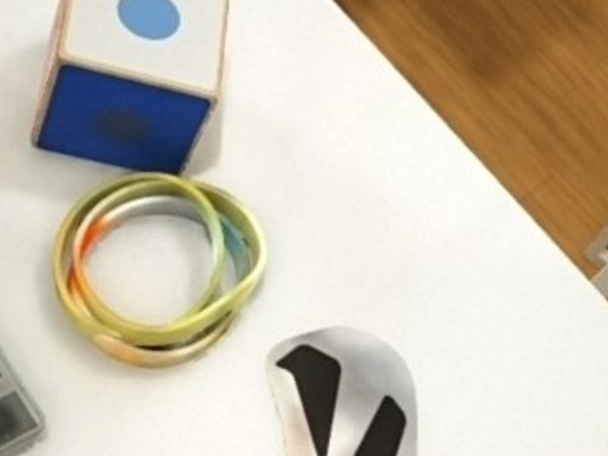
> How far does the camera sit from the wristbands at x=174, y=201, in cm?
48.6 cm
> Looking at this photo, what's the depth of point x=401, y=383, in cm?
48.8 cm
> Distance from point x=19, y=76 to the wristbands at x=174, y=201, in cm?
7.7 cm
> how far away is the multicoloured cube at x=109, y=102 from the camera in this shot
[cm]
46.3 cm
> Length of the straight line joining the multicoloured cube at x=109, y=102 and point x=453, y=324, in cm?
15.6 cm
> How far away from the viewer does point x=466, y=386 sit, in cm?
50.0 cm
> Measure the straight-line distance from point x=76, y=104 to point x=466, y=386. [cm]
17.7 cm
